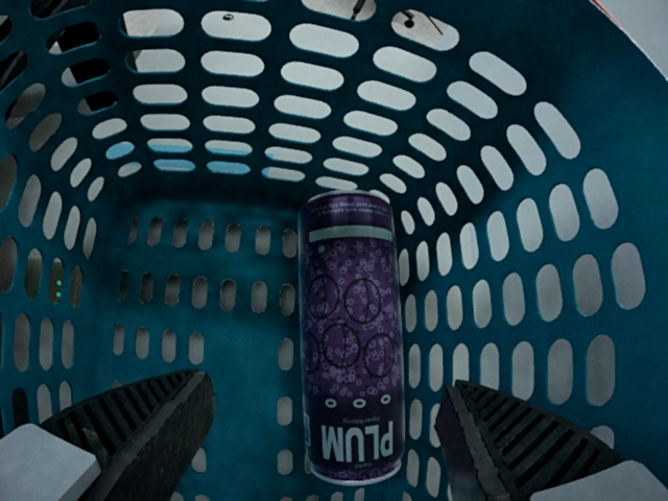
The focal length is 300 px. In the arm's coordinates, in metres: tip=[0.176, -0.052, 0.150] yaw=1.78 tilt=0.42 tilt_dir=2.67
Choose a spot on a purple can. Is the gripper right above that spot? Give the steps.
Purple can: at (341, 350)
Going straight down, the gripper lands at: (288, 372)
Offset right in the image ≈ 0.018 m
Offset up in the image ≈ 0.018 m
Image right, in the arm's axes = (cos(yaw), sin(yaw)) = (cos(1.78), sin(1.78)) = (-0.208, 0.978)
Image up, in the arm's axes = (-sin(yaw), cos(yaw)) = (-0.978, -0.208)
Move = offset right × image right + offset up × image up = 0.018 × (-0.208, 0.978) + 0.018 × (-0.978, -0.208) = (-0.021, 0.014) m
New position = tip + move = (0.176, -0.052) + (-0.021, 0.014) = (0.155, -0.038) m
Length of the move = √((-0.021)² + 0.014²) = 0.025 m
Lined up (within 0.02 m)? 0.025 ≥ 0.02, so no
